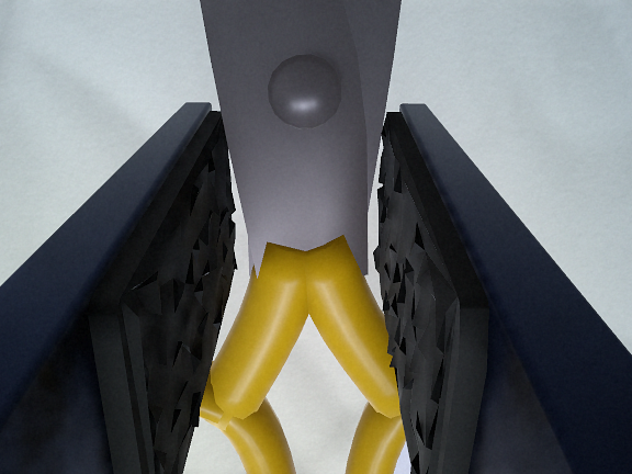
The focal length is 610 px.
- sensor-to-point at 244,383 distance: 9.4 centimeters
- sensor-to-point at 631,65 distance: 22.6 centimeters
- sensor-to-point at 201,122 distance: 7.8 centimeters
- sensor-to-point at 571,240 distance: 23.6 centimeters
